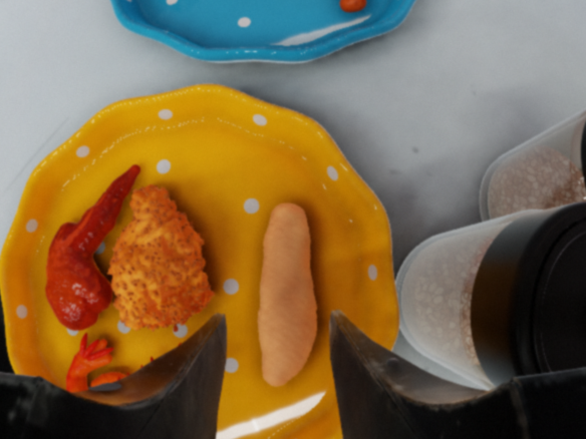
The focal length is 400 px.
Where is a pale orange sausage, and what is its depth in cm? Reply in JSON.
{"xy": [276, 312], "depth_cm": 17.0}
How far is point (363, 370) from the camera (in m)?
0.094
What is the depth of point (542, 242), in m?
0.083
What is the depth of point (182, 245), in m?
0.160
